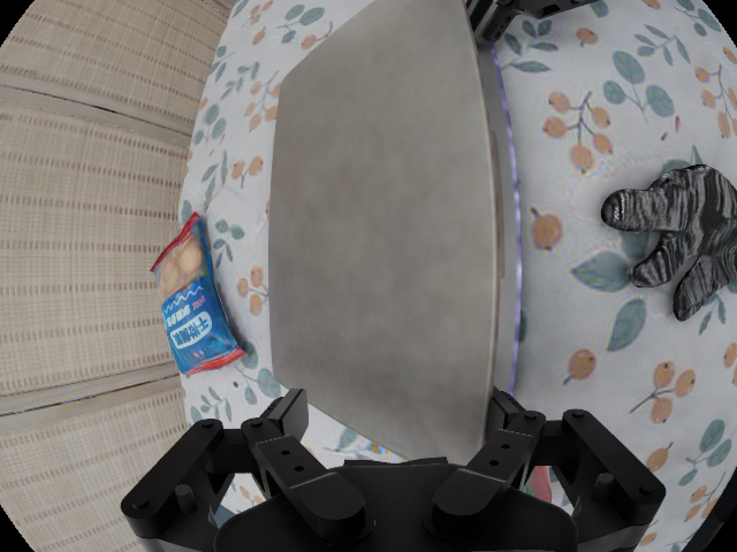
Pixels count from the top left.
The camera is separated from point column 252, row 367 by 29.9 centimeters.
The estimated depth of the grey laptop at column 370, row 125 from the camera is 15.7 centimeters.
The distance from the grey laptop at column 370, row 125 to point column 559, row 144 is 13.9 centimeters.
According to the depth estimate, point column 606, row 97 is 15.0 centimeters from the camera.
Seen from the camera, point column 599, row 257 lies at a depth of 16.5 centimeters.
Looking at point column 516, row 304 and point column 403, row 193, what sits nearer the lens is point column 403, row 193.
